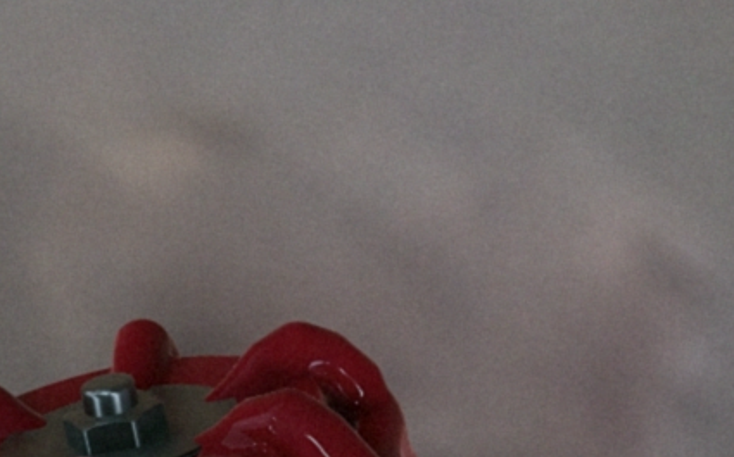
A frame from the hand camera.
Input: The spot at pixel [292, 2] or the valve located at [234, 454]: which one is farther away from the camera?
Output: The spot at pixel [292, 2], it's more distant.
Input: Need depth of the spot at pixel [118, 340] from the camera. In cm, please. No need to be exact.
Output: Looks like 15 centimetres.
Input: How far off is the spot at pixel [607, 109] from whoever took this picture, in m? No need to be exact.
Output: It's about 0.21 metres away.
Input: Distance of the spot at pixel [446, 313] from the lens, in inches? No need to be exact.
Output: Looks like 8 inches.
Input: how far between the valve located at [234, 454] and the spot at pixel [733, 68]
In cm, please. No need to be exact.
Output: About 12 centimetres.
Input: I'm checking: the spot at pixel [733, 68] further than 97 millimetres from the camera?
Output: yes
